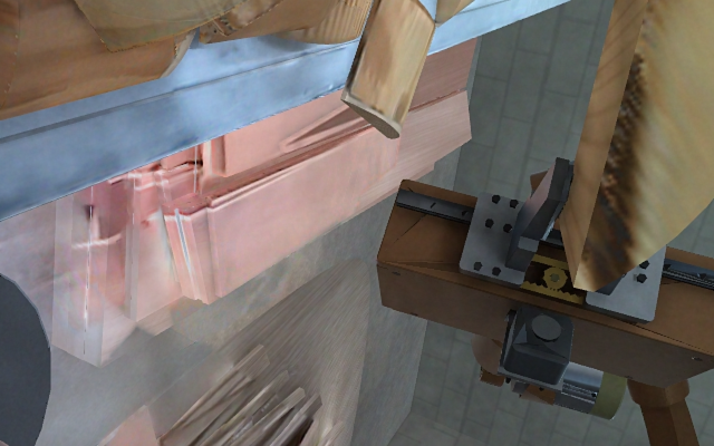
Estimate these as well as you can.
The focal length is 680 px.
Depth to the wooden block at (369, 87), please. -> Approx. 56.8 centimeters.
How far from the camera would you say the pink board at (334, 194) is? -> Approx. 191.5 centimeters.
Find the depth of the point at (157, 47). -> Approx. 32.3 centimeters.
The point at (193, 103) and the point at (90, 75): which one is nearer to the camera? -> The point at (90, 75).
distance from camera to the point at (31, 370)? -> Approx. 104.1 centimeters.
If I'm looking through this camera, how far away is the point at (584, 182)? -> Approx. 19.0 centimeters.
What's the camera depth reading for the point at (6, 439)? -> Approx. 103.5 centimeters.
distance camera the point at (118, 80) -> Approx. 32.1 centimeters.
